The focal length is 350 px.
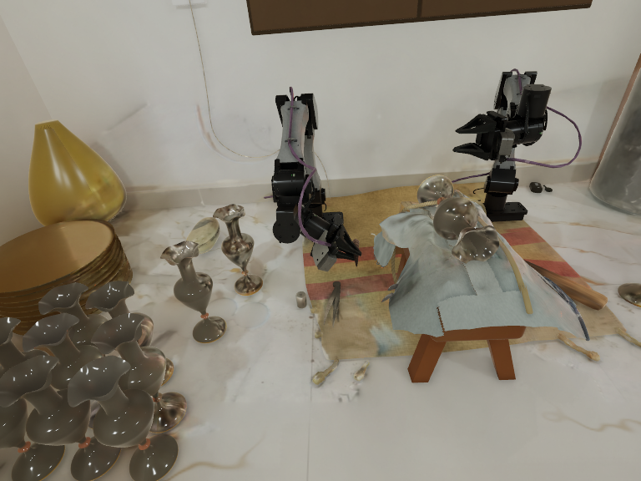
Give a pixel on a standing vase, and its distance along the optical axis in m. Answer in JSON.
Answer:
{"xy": [134, 413], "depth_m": 0.537}

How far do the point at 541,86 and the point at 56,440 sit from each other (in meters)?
1.147

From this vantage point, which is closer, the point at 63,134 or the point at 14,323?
the point at 14,323

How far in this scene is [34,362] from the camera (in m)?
0.537

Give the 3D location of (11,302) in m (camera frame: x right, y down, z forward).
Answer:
(-0.739, 0.149, 0.838)

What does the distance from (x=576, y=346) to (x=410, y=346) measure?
0.352 m

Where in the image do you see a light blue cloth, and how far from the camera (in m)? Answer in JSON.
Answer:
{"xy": [517, 296], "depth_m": 0.565}

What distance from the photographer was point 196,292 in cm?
76.5

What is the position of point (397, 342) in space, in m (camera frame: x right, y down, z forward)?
(0.178, 0.235, 0.807)

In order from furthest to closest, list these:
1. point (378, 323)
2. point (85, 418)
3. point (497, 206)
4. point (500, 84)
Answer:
point (497, 206) → point (500, 84) → point (378, 323) → point (85, 418)

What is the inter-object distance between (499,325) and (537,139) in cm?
53.7

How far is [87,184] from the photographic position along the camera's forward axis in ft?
3.577

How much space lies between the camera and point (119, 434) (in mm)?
519

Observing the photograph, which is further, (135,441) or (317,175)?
(317,175)

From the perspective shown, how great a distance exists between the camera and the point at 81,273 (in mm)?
890

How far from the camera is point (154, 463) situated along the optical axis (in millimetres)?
609

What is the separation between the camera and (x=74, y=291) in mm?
679

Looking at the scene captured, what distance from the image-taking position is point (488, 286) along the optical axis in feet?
1.930

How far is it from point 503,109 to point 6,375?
131.5cm
